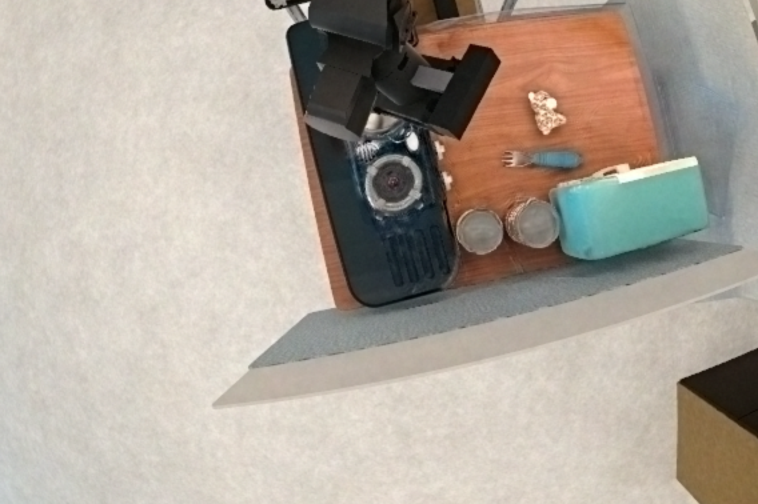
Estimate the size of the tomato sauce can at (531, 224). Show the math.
Physical size ≈ 6.5 cm
Edge pixels: (525, 243), (541, 201)
Apparent size = √((541 − 525)² + (243 − 201)²) = 45 px
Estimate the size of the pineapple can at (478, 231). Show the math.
Physical size ≈ 6.9 cm
Edge pixels: (456, 231), (503, 231)
Apparent size = 503 − 456 = 47 px
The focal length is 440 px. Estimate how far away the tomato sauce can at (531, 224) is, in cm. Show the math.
Distance = focal length × physical size / apparent size = 440 × 6.5 / 45 = 63.6 cm
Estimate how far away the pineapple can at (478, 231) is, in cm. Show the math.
Distance = focal length × physical size / apparent size = 440 × 6.9 / 47 = 64.6 cm
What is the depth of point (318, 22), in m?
0.32
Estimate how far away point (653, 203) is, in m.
0.53
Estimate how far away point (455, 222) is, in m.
0.69
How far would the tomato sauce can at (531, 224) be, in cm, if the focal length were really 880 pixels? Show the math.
Distance = focal length × physical size / apparent size = 880 × 6.5 / 45 = 127.1 cm
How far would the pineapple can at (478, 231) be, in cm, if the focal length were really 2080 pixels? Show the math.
Distance = focal length × physical size / apparent size = 2080 × 6.9 / 47 = 305.4 cm
